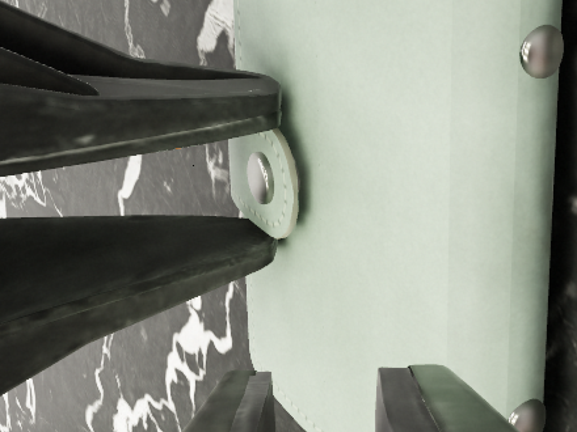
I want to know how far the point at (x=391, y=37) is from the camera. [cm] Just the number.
16.6
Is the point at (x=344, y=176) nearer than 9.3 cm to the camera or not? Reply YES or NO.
NO.
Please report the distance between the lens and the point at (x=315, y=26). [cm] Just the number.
18.1
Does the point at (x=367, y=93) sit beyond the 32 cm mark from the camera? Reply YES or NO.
NO.
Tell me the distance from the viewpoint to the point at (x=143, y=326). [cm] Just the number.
32.5
